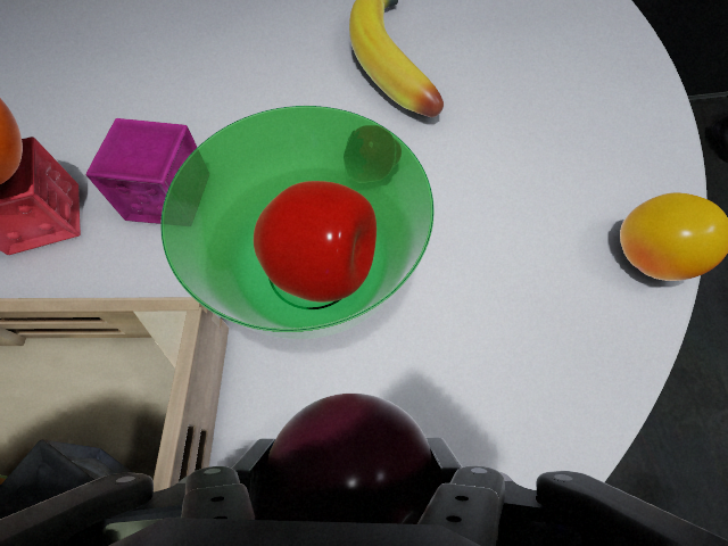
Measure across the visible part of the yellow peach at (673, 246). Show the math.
True size ≈ 6.0 cm
Endpoints: (673, 192), (673, 280)
Apparent size = 280 − 192 = 88 px
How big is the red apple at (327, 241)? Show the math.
True size ≈ 7.9 cm
Endpoints: (253, 241), (376, 241)
Apparent size = 376 − 253 = 123 px
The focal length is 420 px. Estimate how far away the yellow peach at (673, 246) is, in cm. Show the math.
Depth = focal length × true size ÷ apparent size = 420 × 6.0 ÷ 88 = 28.6 cm
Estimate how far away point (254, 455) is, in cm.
12.5
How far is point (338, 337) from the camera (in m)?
0.286
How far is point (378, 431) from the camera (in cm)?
11.8
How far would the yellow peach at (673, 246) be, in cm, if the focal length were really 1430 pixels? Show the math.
Depth = focal length × true size ÷ apparent size = 1430 × 6.0 ÷ 88 = 97.5 cm
